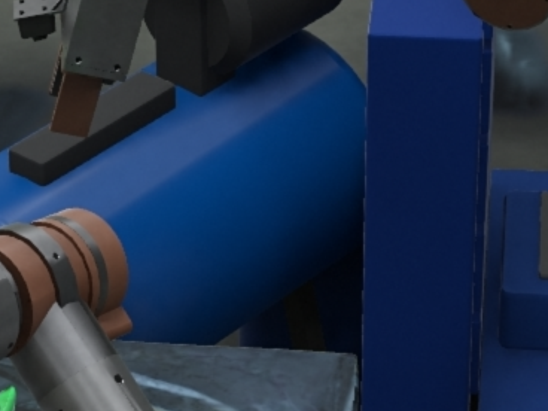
The camera sees the point at (52, 313) at a depth of 4.7 ft.
From the viewpoint of this photo, the point at (539, 146) is 12.2 ft away.
Comparing the point at (72, 63) with the point at (527, 337), the nearer to the camera is the point at (72, 63).
